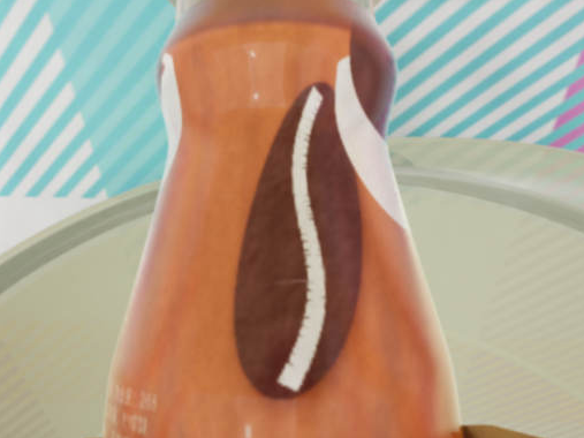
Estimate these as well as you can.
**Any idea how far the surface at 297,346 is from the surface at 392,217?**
The distance of the surface at 297,346 from the surface at 392,217 is about 1.0 inches.

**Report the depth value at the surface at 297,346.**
The distance between the lens and the surface at 297,346 is 2.6 inches.

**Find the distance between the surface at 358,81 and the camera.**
The distance between the lens and the surface at 358,81 is 3.2 inches.

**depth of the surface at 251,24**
The distance between the lens and the surface at 251,24 is 3.0 inches.

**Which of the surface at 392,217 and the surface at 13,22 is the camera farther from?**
Between the surface at 392,217 and the surface at 13,22, the object deeper in the scene is the surface at 13,22.

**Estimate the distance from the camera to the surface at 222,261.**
Looking through the camera, the surface at 222,261 is about 2.8 inches away.

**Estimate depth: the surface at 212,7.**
Looking through the camera, the surface at 212,7 is about 3.2 inches away.

